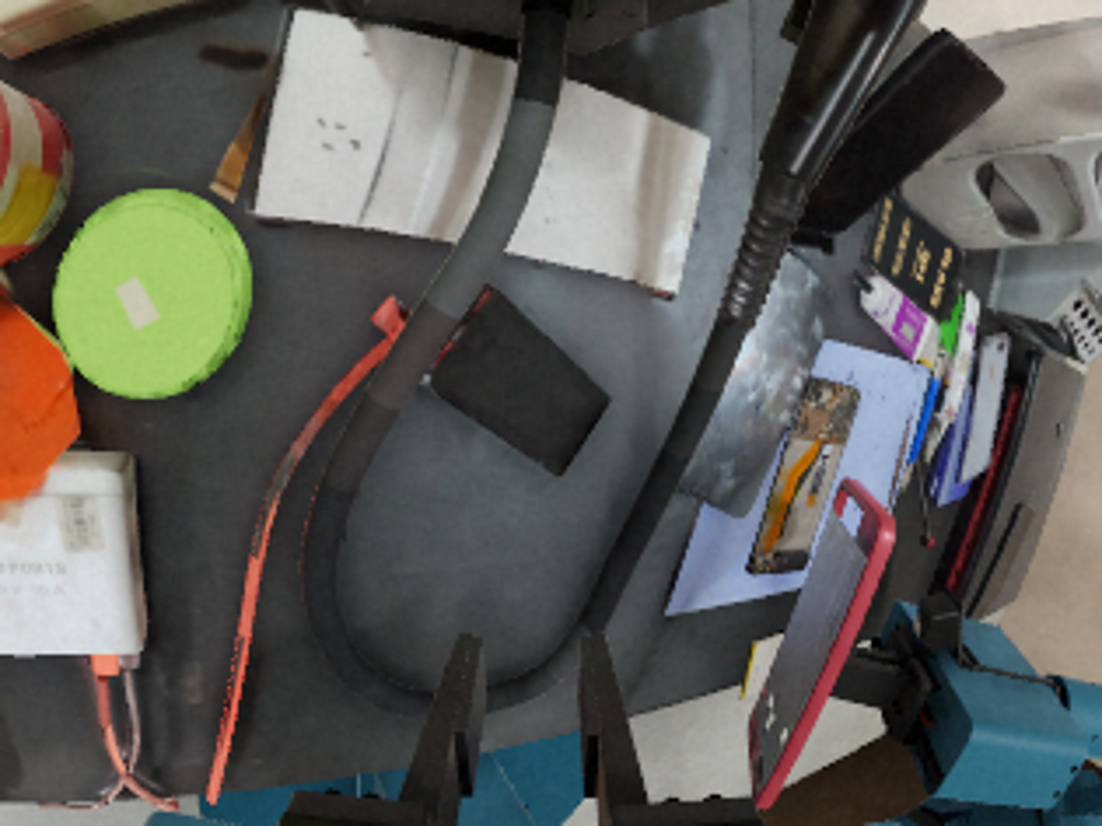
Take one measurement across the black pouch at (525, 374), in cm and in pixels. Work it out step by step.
Physical span ≈ 5.1 cm
Opposite edges: (489, 430), (550, 339)
Apparent span = √((550 - 489)² + (430 - 339)²) = 110 px
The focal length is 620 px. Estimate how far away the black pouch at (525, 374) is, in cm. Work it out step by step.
Depth = focal length · physical span / apparent span = 620 · 5.1 / 110 = 28.7 cm
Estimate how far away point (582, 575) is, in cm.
36.5
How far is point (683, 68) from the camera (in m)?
0.265
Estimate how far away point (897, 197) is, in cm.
36.8
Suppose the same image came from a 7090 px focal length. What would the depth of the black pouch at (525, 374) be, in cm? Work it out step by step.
Depth = focal length · physical span / apparent span = 7090 · 5.1 / 110 = 328.7 cm
